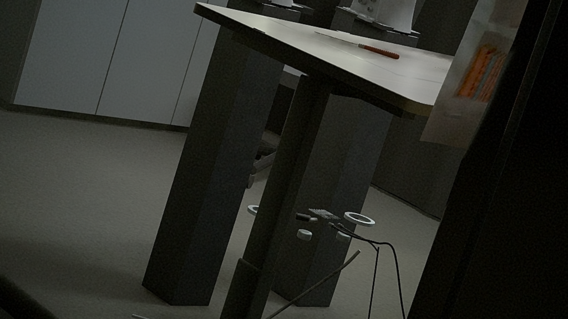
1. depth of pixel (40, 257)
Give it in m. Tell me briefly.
Maybe 4.00 m.
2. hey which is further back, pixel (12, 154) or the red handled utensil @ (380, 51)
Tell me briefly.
I'd go with pixel (12, 154).
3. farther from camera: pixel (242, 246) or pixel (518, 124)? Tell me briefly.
Pixel (242, 246) is the more distant one.
